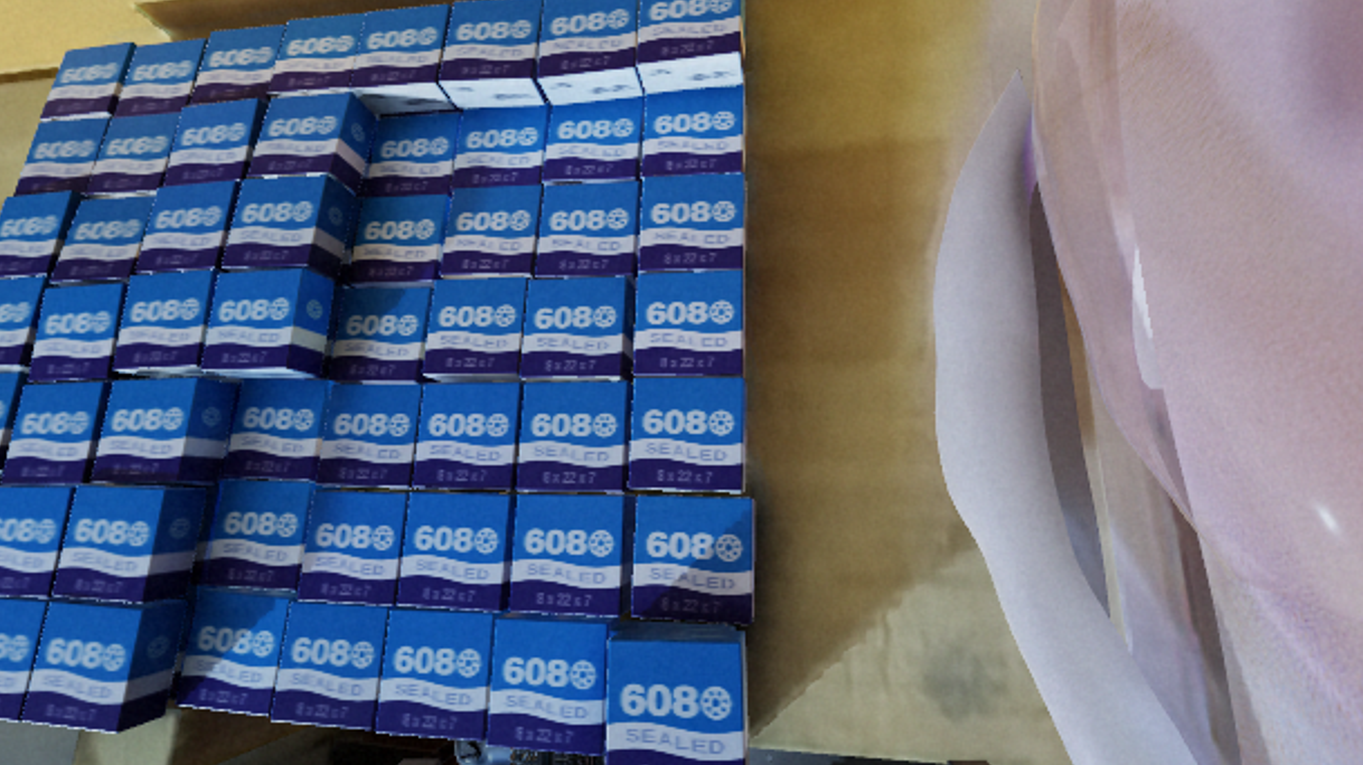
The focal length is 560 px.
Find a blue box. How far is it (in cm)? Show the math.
Position in the image: (672, 712)
Edges: (607, 712), (746, 712)
Span in pixels = 746 − 607 = 139 px
Actual span ≈ 3.7 cm
Distance from the camera = focal length × actual span ÷ span in pixels = 560 × 3.7 ÷ 139 = 14.9 cm
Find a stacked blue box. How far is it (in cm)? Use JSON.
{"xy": [124, 672], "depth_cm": 16.9}
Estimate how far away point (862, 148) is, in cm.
20.0
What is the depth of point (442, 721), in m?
0.17
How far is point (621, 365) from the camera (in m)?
0.18
